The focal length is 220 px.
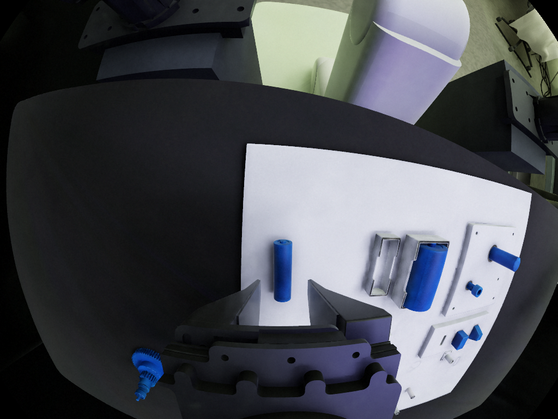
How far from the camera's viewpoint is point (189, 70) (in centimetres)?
16.4

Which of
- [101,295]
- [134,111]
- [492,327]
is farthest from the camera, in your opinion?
[492,327]

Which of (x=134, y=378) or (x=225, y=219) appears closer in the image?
(x=225, y=219)

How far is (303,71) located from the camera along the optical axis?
0.725 meters

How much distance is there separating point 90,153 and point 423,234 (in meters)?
0.337

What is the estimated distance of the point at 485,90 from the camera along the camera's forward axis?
7.92 inches

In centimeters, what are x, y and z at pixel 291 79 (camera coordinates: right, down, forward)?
(4.5, -47.7, 73.2)

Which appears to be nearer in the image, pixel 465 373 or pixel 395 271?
pixel 395 271

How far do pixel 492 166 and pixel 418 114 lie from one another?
13.0 cm

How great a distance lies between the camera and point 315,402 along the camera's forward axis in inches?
1.95

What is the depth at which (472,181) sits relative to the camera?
0.168m

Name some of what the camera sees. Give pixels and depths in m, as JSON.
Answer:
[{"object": "blue peg", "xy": [498, 255], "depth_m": 0.159}, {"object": "thick blue cylinder", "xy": [434, 254], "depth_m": 0.148}, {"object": "thin blue cylinder", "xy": [283, 263], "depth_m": 0.165}]

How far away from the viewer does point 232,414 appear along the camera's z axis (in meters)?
0.049

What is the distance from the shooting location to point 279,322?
0.191 m

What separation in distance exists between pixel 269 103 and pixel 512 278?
15.93 inches

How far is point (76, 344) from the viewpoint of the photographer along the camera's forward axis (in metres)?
0.217

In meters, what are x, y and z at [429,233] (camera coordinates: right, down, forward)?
(0.141, 0.022, 0.177)

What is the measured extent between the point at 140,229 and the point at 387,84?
12.44 inches
